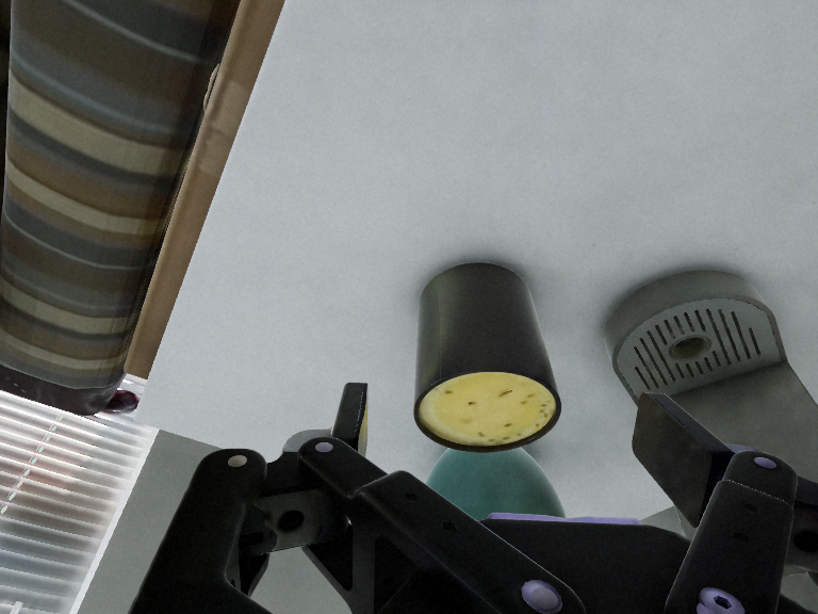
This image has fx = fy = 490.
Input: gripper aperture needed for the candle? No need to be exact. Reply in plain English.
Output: The physical width of the candle comes out to 3 inches.
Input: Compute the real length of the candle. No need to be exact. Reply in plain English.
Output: The longest visible dimension of the candle is 5 inches.
